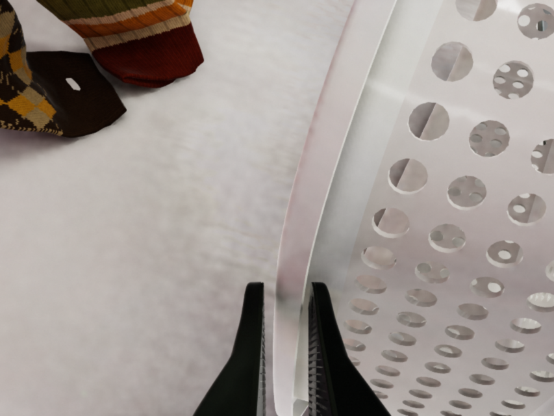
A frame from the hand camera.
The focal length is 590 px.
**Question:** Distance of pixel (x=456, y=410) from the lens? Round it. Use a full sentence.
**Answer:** From where the picture was taken, pixel (x=456, y=410) is about 19 cm away.

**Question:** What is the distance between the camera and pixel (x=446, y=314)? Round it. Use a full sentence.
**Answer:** The estimated depth of pixel (x=446, y=314) from the camera is 15 cm.

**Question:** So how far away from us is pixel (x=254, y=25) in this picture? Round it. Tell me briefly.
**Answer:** The camera is separated from pixel (x=254, y=25) by 44 cm.

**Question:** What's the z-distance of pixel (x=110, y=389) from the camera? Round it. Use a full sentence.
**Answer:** From where the picture was taken, pixel (x=110, y=389) is about 29 cm away.

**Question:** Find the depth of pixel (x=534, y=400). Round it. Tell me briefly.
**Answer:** Judging by eye, pixel (x=534, y=400) is 17 cm from the camera.

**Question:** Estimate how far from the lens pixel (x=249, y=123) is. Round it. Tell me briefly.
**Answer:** The z-distance from the camera to pixel (x=249, y=123) is 39 cm.

